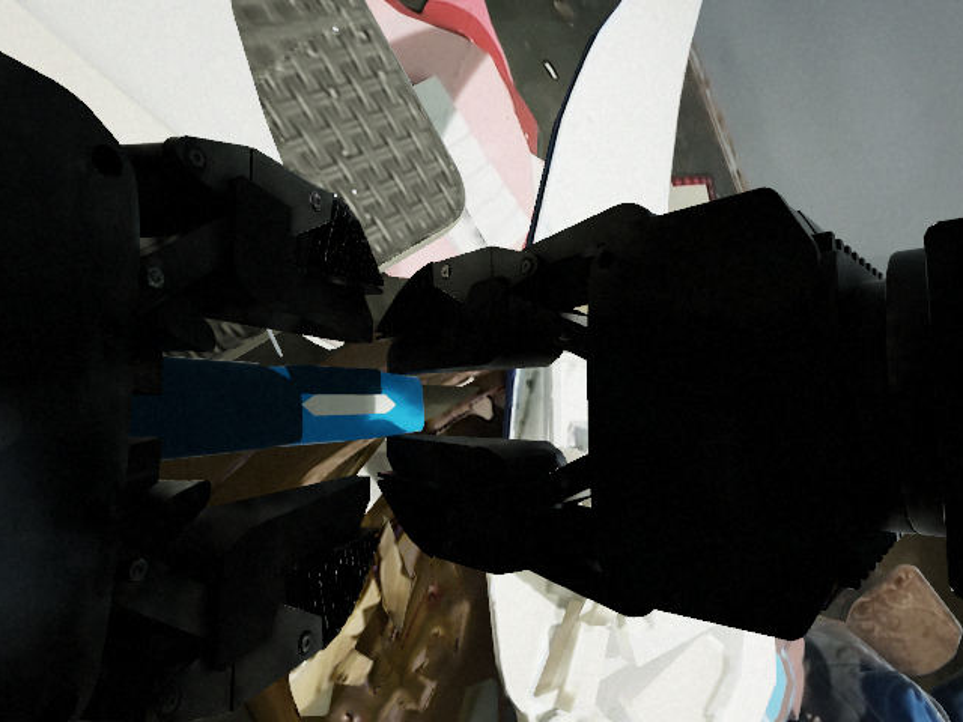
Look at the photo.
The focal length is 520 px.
Pixel column 572, row 205 is on the left or the right of the end effector?
=> right
Which way and how far, horizontally and vertically, to line the fingers up with pixel column 659, row 637?
=> right by 127 millimeters, then down by 186 millimeters
Please find the distance between the cardboard scrap at column 390, row 591 and the gripper's fingertips.
=> 242 millimeters
Relative to the gripper's current aim, how far over and up or down is pixel column 303, row 39?
=> left by 77 millimeters, then up by 204 millimeters
how much up/down does the arm need to go, in the end effector's frame, to face pixel column 572, row 205 straight on
=> up by 164 millimeters
Would the hand remain short of pixel column 659, row 637 following a 180 millimeters forward move along its axis?
=> yes
Is the gripper going to be short of pixel column 303, row 39 even after moving 40 millimeters in the direction it points?
=> yes
Please estimate how far pixel column 572, row 205 lies ahead of the gripper tips along its pointing axis.
=> 232 millimeters
